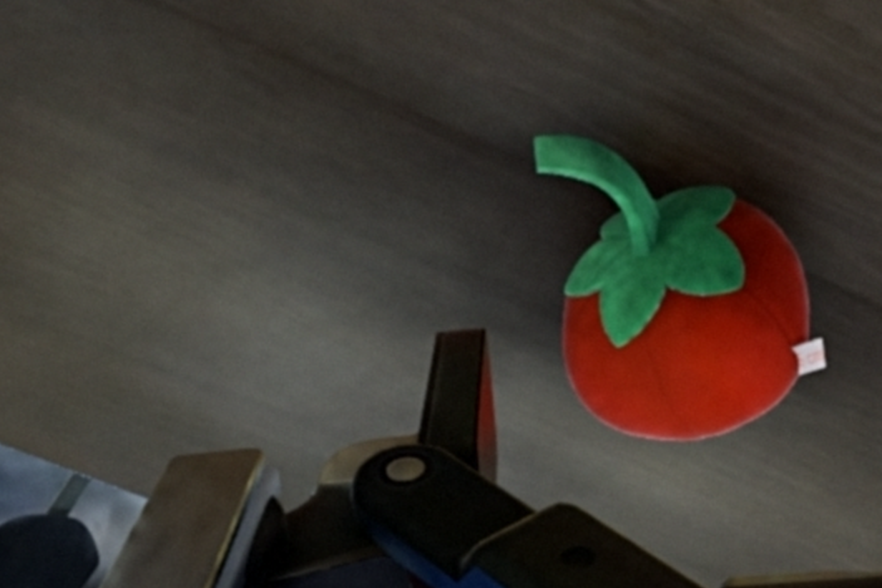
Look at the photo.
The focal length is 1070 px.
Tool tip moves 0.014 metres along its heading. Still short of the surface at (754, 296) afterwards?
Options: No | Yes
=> Yes
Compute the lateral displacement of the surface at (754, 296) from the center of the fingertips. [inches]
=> right by 0.4 inches
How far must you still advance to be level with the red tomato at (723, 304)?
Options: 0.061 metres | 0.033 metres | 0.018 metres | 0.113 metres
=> 0.033 metres
